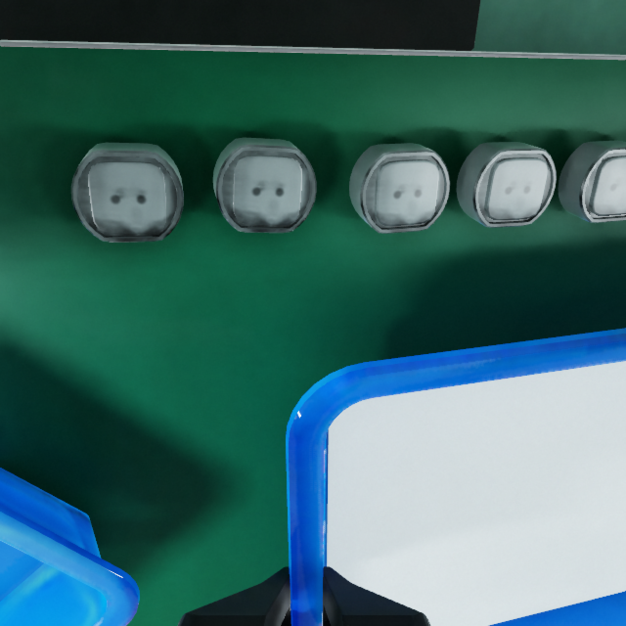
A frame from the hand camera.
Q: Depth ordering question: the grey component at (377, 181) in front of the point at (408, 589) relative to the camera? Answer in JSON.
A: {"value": true}
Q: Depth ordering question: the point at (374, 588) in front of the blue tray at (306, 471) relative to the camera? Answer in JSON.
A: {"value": false}
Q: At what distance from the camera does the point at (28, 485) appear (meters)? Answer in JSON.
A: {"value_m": 0.188}
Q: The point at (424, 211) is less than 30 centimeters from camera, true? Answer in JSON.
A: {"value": true}
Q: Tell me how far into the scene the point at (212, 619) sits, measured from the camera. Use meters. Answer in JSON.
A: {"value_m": 0.120}
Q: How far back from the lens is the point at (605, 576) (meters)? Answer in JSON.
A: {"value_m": 0.253}
